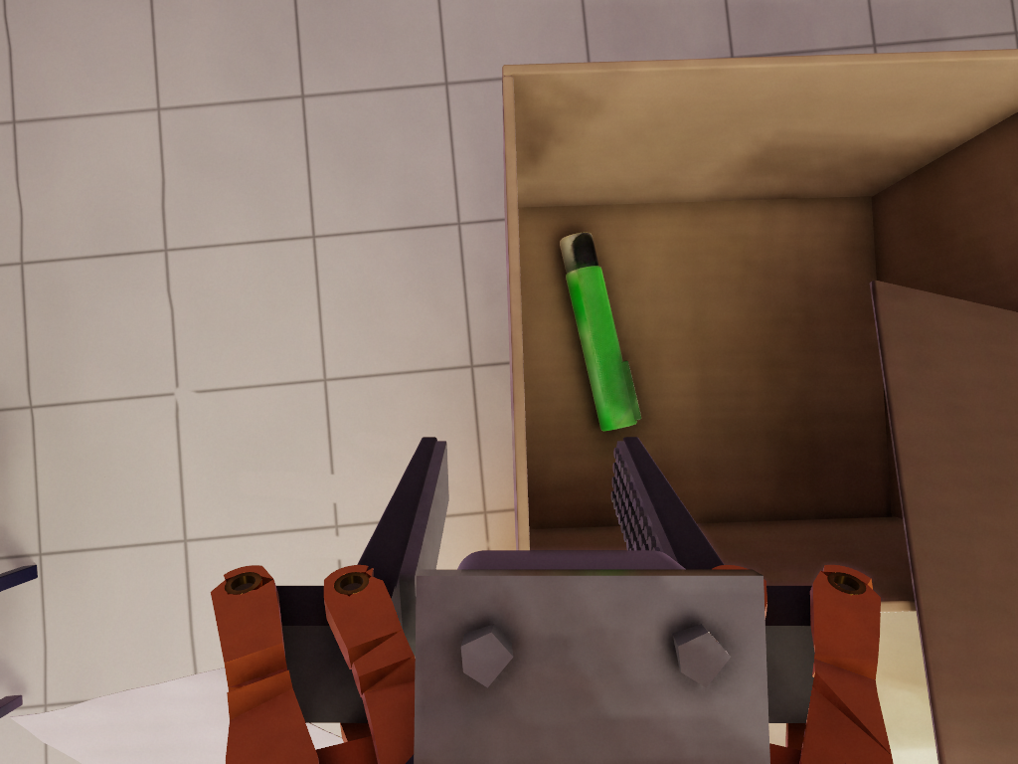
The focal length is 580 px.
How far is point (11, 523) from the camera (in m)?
1.33
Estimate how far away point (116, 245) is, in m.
1.36
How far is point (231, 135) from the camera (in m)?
1.37
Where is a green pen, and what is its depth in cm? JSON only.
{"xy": [613, 397], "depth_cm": 31.7}
